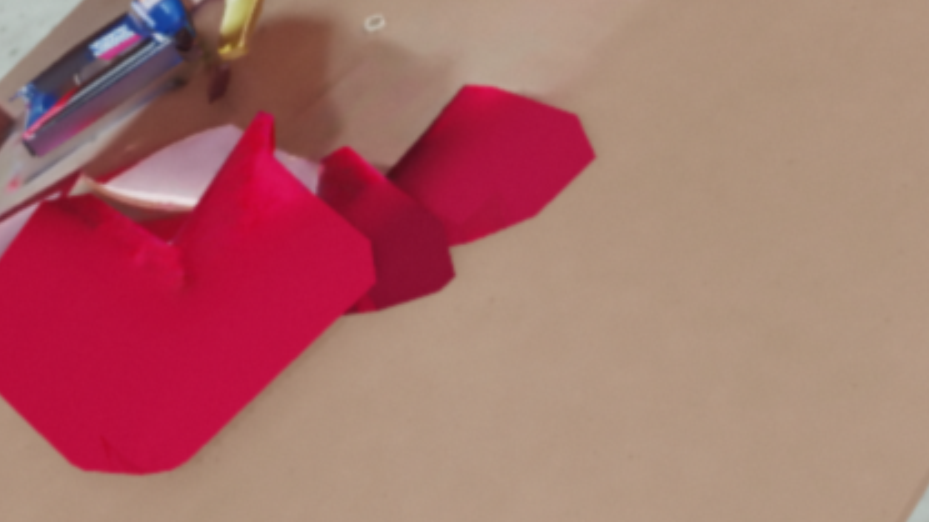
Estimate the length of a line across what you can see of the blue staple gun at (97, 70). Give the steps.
Real size ≈ 21.0 cm
Edges: (26, 115), (190, 13)
Size in pixels = sqrt((190 - 26)^2 + (115 - 13)^2) = 193 px
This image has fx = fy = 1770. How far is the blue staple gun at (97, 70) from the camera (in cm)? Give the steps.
Depth = focal length * real size / size in pixels = 1770 * 21.0 / 193 = 192.6 cm
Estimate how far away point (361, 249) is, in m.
1.574
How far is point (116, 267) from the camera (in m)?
1.644
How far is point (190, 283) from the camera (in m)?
1.602
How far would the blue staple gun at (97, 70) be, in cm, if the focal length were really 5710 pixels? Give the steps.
Depth = focal length * real size / size in pixels = 5710 * 21.0 / 193 = 621.3 cm
